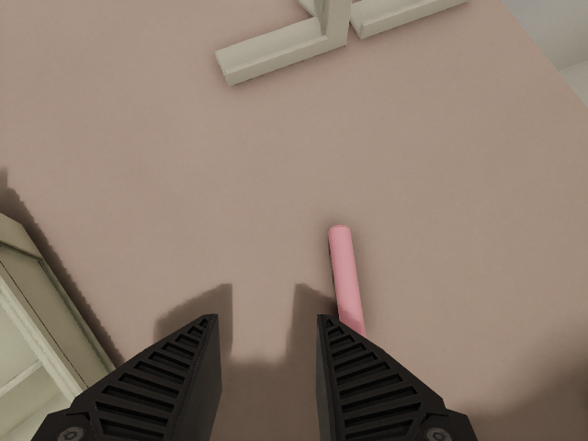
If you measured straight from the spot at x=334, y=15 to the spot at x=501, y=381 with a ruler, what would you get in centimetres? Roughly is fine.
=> 20
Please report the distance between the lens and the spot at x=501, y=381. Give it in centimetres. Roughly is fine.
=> 21
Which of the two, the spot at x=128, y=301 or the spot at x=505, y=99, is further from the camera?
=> spot at x=505, y=99
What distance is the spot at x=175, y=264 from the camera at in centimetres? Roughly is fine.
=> 23
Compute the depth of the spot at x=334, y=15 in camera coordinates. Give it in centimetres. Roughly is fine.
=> 24
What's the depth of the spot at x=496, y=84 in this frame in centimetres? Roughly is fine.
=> 26
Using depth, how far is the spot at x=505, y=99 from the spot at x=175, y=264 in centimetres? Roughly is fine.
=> 20
